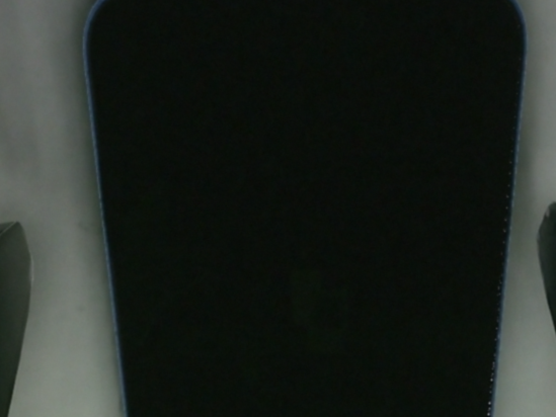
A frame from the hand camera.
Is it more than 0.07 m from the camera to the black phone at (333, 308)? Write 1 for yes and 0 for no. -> 1
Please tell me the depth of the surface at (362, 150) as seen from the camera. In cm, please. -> 14.6 cm
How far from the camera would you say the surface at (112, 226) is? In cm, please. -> 15.3 cm
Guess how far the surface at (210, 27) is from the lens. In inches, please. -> 5.4 in
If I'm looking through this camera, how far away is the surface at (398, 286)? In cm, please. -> 15.7 cm
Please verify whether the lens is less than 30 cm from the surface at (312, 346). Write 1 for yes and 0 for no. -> 1
